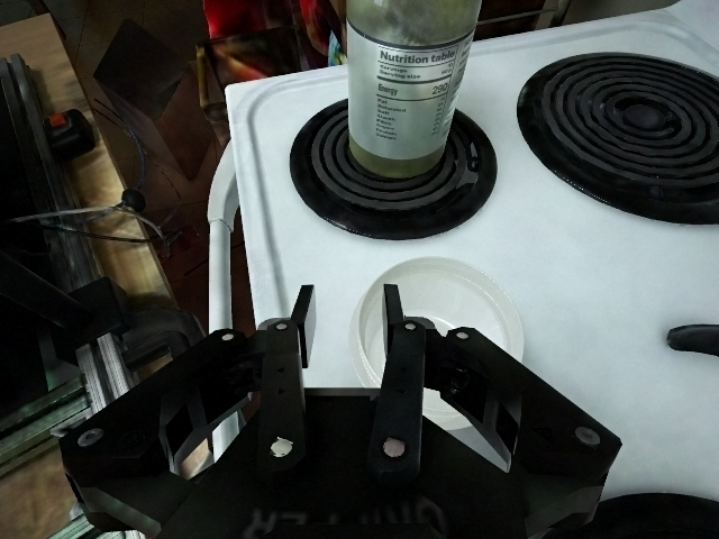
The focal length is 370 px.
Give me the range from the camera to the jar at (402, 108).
That's 25.2 cm.

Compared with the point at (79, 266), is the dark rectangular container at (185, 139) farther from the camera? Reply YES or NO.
YES

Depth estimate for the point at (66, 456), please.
It's about 8.4 cm away.

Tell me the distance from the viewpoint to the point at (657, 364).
It's roughly 24.5 cm from the lens.

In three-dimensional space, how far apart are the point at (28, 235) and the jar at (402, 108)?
Just about 55.7 cm.

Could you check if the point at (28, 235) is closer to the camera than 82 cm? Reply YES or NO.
YES

